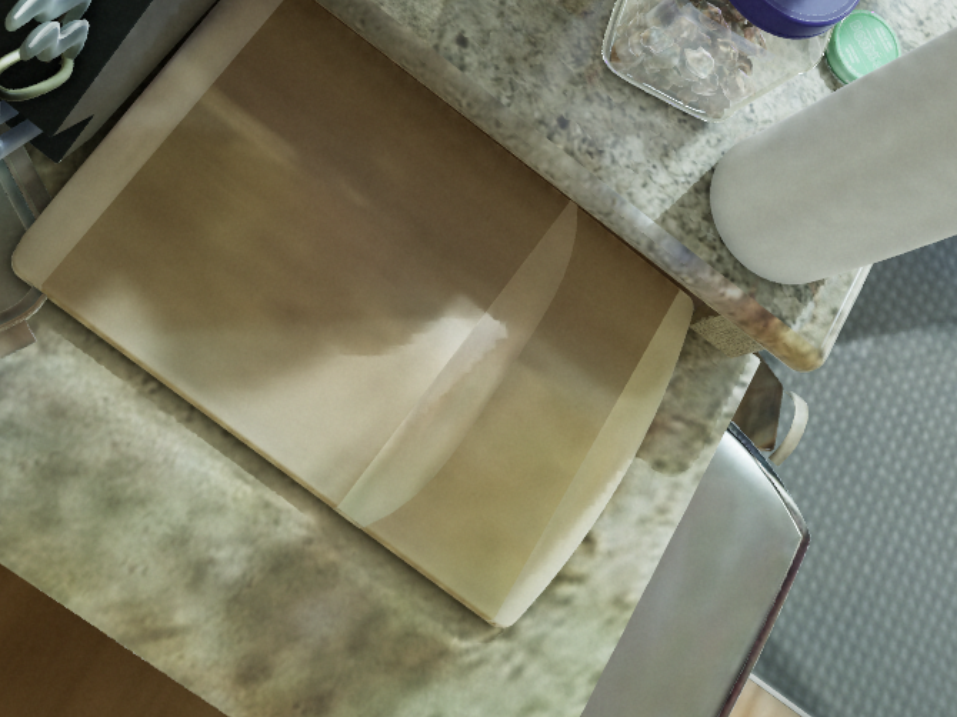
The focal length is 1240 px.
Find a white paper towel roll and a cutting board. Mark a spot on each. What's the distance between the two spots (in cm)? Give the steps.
White paper towel roll: at (914, 120), depth: about 78.0 cm
Cutting board: at (436, 324), depth: about 100.1 cm
Offset across the image: about 33.4 cm
Depth offset = 100.1 - 78.0 = 22.1 cm
Total distance = sqrt(offset across the image^2 + depth offset^2) = sqrt(33.4^2 + 22.1^2) = 40.0 cm
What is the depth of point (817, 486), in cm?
210.1
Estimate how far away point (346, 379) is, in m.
0.96
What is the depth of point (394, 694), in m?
0.94
